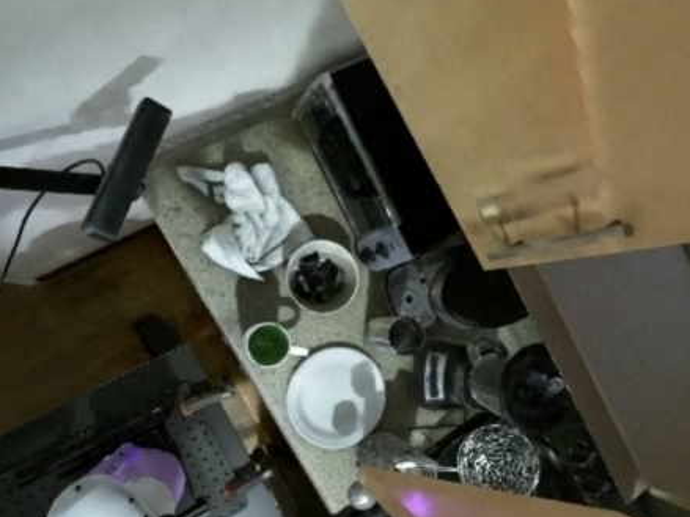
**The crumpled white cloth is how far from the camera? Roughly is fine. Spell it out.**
four feet

